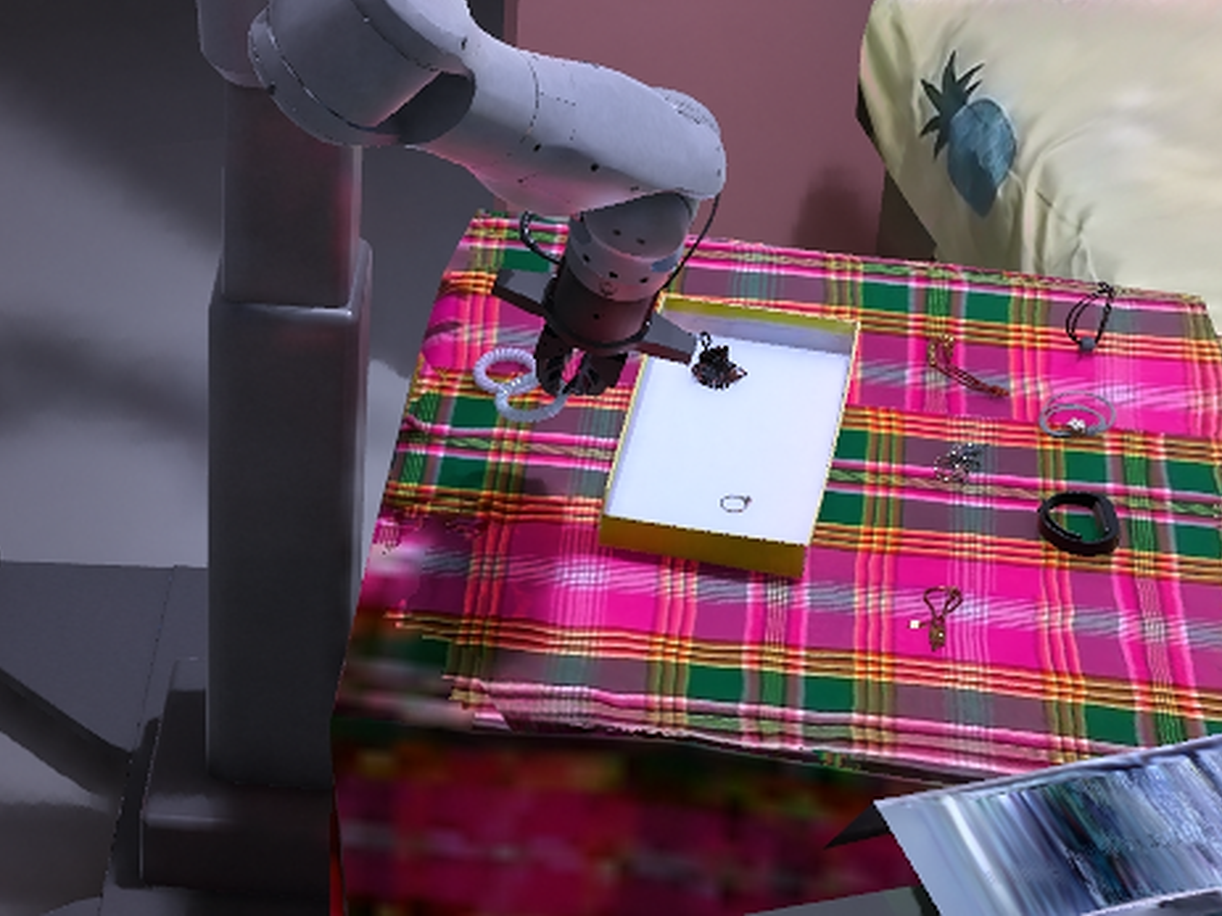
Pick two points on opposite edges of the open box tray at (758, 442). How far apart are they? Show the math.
Physical size ≈ 15.7 cm
Edges: (628, 411), (833, 456)
Apparent size = sqrt((833 - 628)^2 + (456 - 411)^2) = 210 px
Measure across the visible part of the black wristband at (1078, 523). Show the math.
Physical size ≈ 5.9 cm
Edges: (1037, 523), (1119, 523)
Apparent size = 1119 - 1037 = 82 px
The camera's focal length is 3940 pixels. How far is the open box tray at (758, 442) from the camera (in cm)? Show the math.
Depth = focal length * physical size / apparent size = 3940 * 15.7 / 210 = 294.6 cm
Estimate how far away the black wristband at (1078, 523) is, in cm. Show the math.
Depth = focal length * physical size / apparent size = 3940 * 5.9 / 82 = 283.5 cm
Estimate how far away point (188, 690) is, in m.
3.447
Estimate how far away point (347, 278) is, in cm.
304.9
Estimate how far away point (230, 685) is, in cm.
328.4
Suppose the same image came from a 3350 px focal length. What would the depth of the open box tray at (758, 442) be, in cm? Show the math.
Depth = focal length * physical size / apparent size = 3350 * 15.7 / 210 = 250.5 cm
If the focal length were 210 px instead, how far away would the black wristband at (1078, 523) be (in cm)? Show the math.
Depth = focal length * physical size / apparent size = 210 * 5.9 / 82 = 15.1 cm
